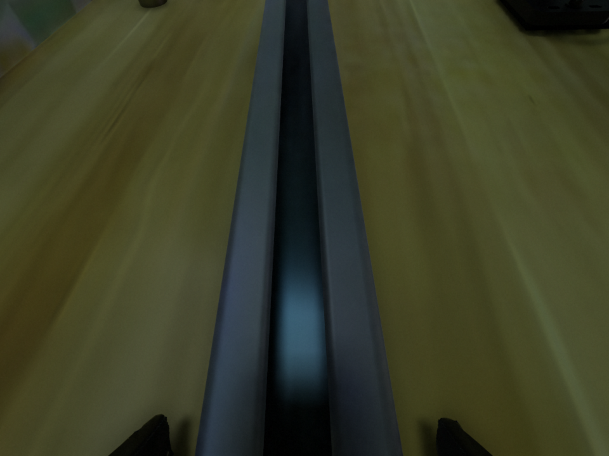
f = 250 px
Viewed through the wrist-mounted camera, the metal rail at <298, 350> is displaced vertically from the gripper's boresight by 0.6 cm up.
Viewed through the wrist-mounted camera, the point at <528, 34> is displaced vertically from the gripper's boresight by 20.5 cm up.
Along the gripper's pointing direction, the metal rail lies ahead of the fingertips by 3.0 cm.
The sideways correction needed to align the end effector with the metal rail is 0.1 cm left.
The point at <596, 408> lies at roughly 9.7 cm from the camera.
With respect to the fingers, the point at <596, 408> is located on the right.
